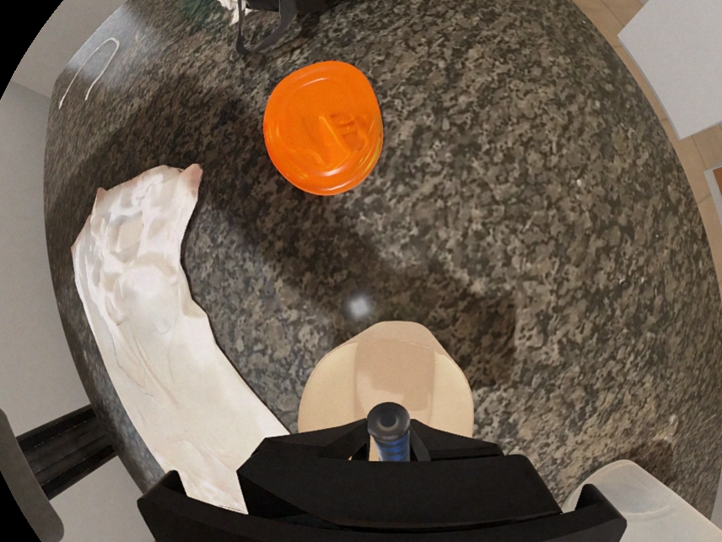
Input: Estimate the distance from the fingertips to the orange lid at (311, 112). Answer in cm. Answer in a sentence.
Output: The distance from the fingertips to the orange lid at (311, 112) is 24.3 cm.
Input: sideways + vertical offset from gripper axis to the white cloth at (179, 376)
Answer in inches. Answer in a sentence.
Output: It's 8.4 in to the left and 0.9 in down in the gripper's frame.
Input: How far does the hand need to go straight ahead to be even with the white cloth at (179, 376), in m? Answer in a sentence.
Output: The axial distance from the jaws to the white cloth at (179, 376) is 0.096 m.
